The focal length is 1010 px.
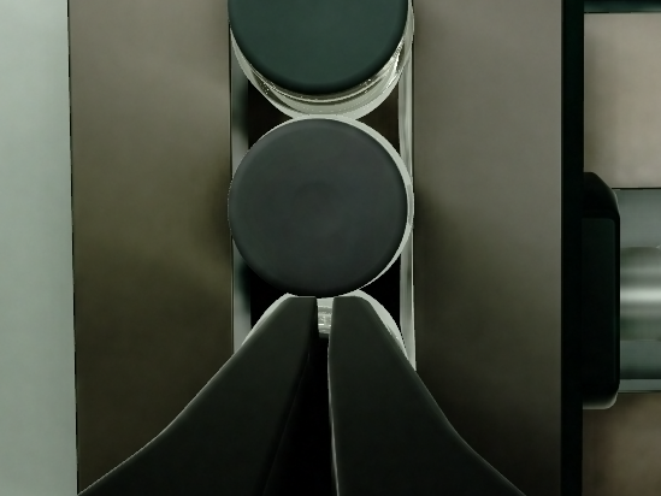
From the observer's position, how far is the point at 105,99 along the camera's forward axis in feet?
0.393

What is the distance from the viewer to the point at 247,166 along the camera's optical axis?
0.341 ft

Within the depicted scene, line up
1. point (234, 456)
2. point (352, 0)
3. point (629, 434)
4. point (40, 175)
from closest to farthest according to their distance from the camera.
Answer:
point (234, 456), point (352, 0), point (629, 434), point (40, 175)

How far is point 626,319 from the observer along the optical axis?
0.125 meters

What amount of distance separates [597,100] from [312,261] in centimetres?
5.4

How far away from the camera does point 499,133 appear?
11.9 cm

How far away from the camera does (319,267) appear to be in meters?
0.104

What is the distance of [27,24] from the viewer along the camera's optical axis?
0.536 ft

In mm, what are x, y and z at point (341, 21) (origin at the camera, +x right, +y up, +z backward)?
(1, 23, -103)

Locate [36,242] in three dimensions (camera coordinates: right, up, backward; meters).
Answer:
(-0.048, 0.001, -0.166)

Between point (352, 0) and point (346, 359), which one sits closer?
point (346, 359)

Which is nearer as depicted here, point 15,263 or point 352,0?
point 352,0

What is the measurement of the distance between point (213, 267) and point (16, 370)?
0.205ft

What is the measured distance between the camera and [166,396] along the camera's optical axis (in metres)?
0.122

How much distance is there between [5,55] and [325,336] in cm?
9.1

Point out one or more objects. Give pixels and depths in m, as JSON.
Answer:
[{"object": "white strip", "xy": [407, 289], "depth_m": 0.119}, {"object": "dark rubber stopper", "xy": [297, 222], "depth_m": 0.104}]

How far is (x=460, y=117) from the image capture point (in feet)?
0.389
